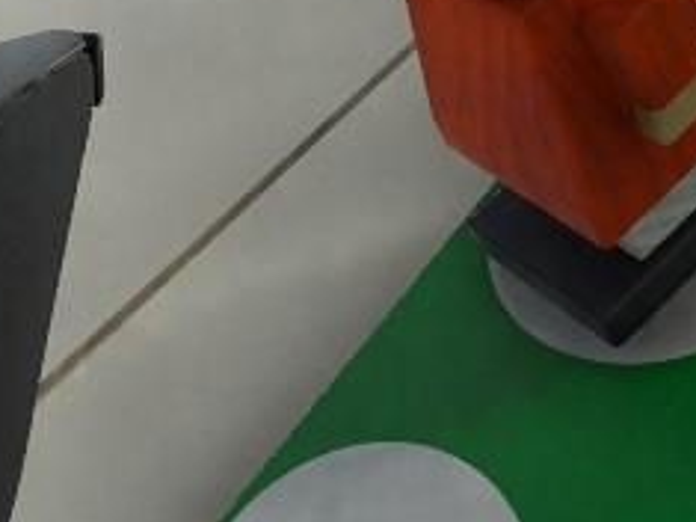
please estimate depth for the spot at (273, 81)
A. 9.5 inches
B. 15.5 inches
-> A.
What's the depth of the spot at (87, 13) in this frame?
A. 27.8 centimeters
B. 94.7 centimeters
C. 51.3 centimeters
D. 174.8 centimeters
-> A.
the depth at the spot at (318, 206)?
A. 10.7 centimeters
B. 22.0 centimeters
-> B.
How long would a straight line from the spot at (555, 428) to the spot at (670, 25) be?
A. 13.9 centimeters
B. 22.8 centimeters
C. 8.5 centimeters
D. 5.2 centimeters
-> D.
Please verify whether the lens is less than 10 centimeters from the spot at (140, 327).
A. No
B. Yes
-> A.
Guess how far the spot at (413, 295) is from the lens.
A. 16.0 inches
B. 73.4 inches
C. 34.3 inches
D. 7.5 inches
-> D.
